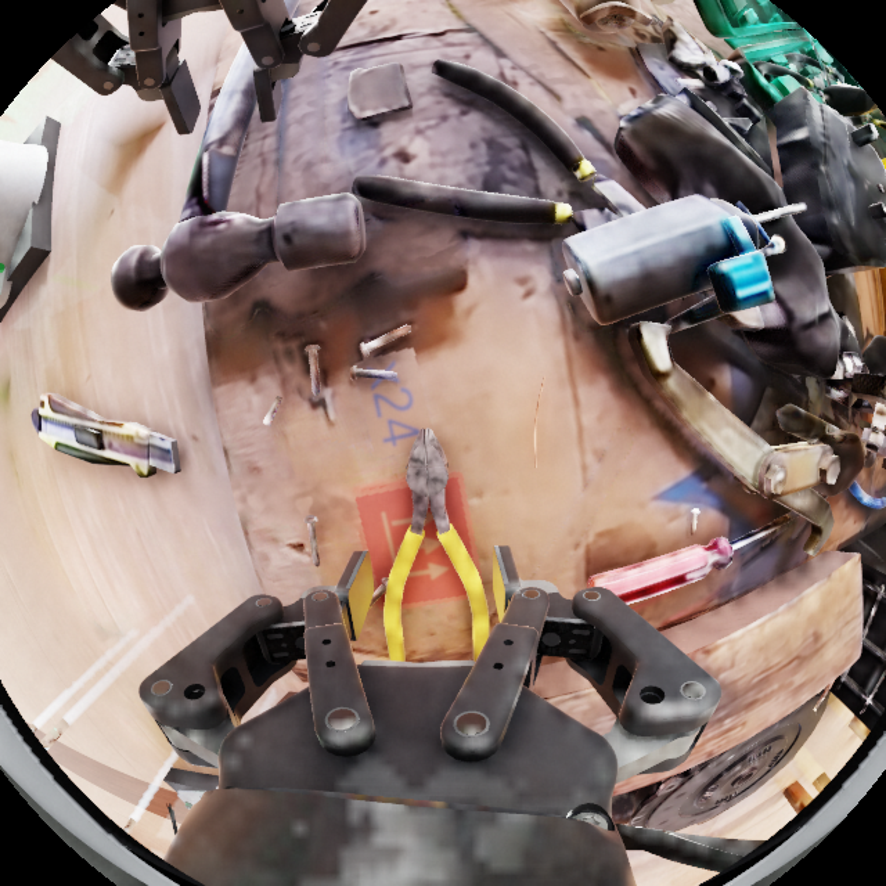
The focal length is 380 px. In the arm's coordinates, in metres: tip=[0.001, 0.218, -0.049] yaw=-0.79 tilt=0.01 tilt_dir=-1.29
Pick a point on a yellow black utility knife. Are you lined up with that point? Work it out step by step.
Yellow black utility knife: pixel (144, 451)
Going straight down, the gripper lands at: (432, 555)
Error right in the picture ≈ -0.157 m
Error up in the picture ≈ 0.054 m
Picture right, in the arm's axes = (cos(yaw), sin(yaw)) = (cos(-0.79), sin(-0.79)) = (0.704, -0.710)
Picture up, in the arm's axes = (-sin(yaw), cos(yaw)) = (0.710, 0.704)
Move = error right · picture right + error up · picture up = -0.157 · (0.704, -0.710) + 0.054 · (0.710, 0.704) = (-0.072, 0.149) m
New position = tip + move = (0.001, 0.218) + (-0.072, 0.149) = (-0.071, 0.367) m
Distance to move = √((-0.072)² + 0.149²) = 0.165 m
Lined up (within 0.02 m)? 0.165 ≥ 0.02, so no
